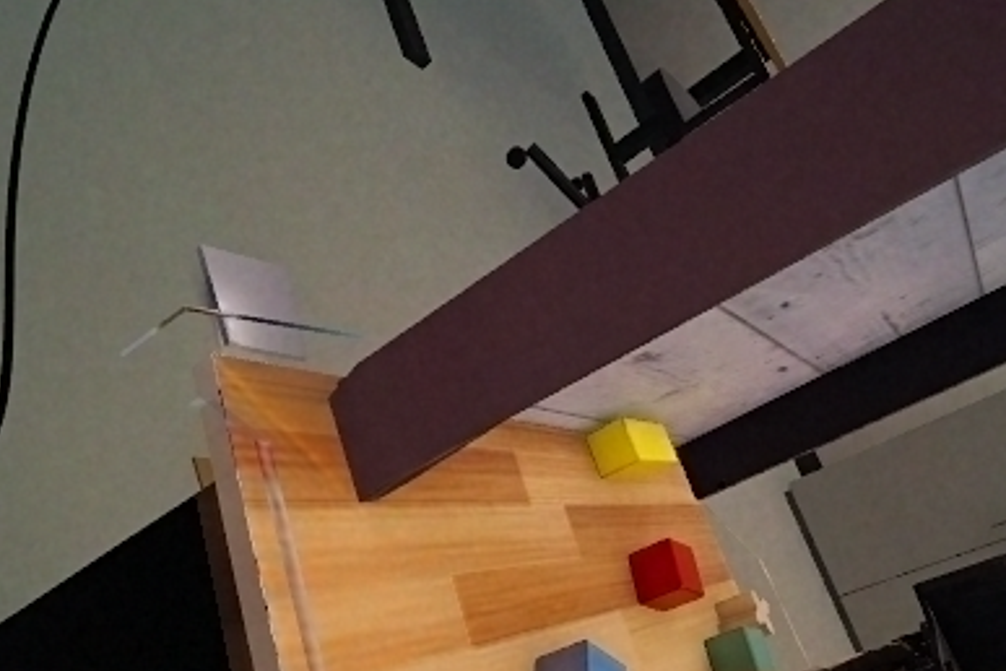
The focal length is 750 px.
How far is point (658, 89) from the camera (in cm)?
184.5
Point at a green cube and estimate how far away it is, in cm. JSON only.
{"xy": [734, 667], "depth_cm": 44.4}
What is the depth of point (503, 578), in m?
0.328
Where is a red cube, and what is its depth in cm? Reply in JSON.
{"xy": [666, 591], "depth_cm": 40.7}
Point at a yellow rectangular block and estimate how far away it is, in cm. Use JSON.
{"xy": [632, 446], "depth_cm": 43.7}
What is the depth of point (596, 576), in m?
0.394
